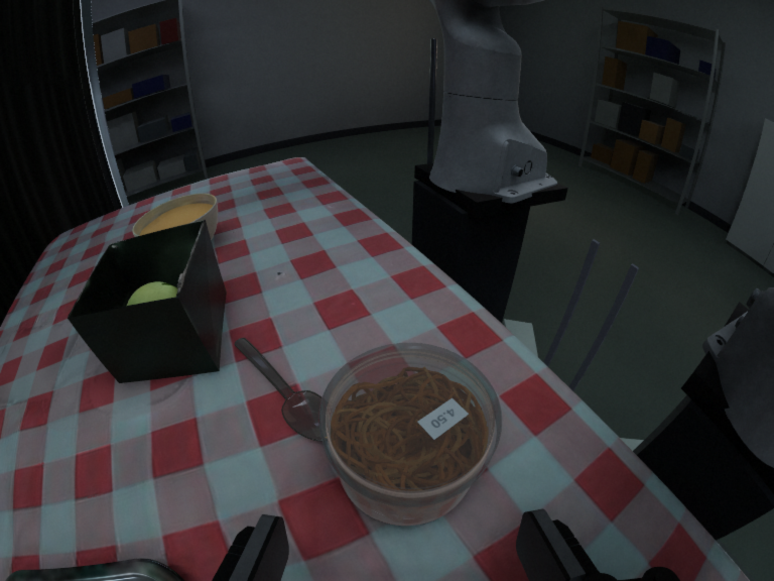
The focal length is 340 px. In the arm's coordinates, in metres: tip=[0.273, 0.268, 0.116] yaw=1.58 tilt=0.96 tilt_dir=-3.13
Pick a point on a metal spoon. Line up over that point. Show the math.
Metal spoon: pixel (293, 414)
Where the gripper would land: (399, 552)
Offset right in the image ≈ -0.069 m
Offset up in the image ≈ 0.090 m
Image right, in the arm's axes = (cos(yaw), sin(yaw)) = (cos(1.58), sin(1.58)) = (-0.009, 1.000)
Image up, in the arm's axes = (-sin(yaw), cos(yaw)) = (-1.000, -0.009)
Move = offset right * image right + offset up * image up = -0.069 * (-0.009, 1.000) + 0.090 * (-1.000, -0.009) = (-0.089, -0.070) m
Target = tip + move = (0.273, 0.268) + (-0.089, -0.070) = (0.184, 0.198) m
Distance to move = sqrt((-0.089)^2 + (-0.070)^2) = 0.113 m
Lined up before moving (within 0.02 m)? 0.113 >= 0.02, so no
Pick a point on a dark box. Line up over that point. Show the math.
Dark box: pixel (109, 321)
Where the gripper would land: (399, 552)
Offset right in the image ≈ -0.200 m
Offset up in the image ≈ 0.104 m
Image right, in the arm's axes = (cos(yaw), sin(yaw)) = (cos(1.58), sin(1.58)) = (-0.009, 1.000)
Image up, in the arm's axes = (-sin(yaw), cos(yaw)) = (-1.000, -0.009)
Move = offset right * image right + offset up * image up = -0.200 * (-0.009, 1.000) + 0.104 * (-1.000, -0.009) = (-0.102, -0.201) m
Target = tip + move = (0.273, 0.268) + (-0.102, -0.201) = (0.171, 0.067) m
Distance to move = sqrt((-0.102)^2 + (-0.201)^2) = 0.225 m
Lined up before moving (within 0.02 m)? 0.225 >= 0.02, so no
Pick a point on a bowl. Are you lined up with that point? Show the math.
Bowl: pixel (211, 224)
Where the gripper would land: (399, 552)
Offset right in the image ≈ -0.213 m
Offset up in the image ≈ 0.306 m
Image right, in the arm's axes = (cos(yaw), sin(yaw)) = (cos(1.58), sin(1.58)) = (-0.009, 1.000)
Image up, in the arm's axes = (-sin(yaw), cos(yaw)) = (-1.000, -0.009)
Move = offset right * image right + offset up * image up = -0.213 * (-0.009, 1.000) + 0.306 * (-1.000, -0.009) = (-0.304, -0.216) m
Target = tip + move = (0.273, 0.268) + (-0.304, -0.216) = (-0.031, 0.052) m
Distance to move = sqrt((-0.304)^2 + (-0.216)^2) = 0.373 m
Lined up (within 0.02 m)? 0.373 >= 0.02, so no
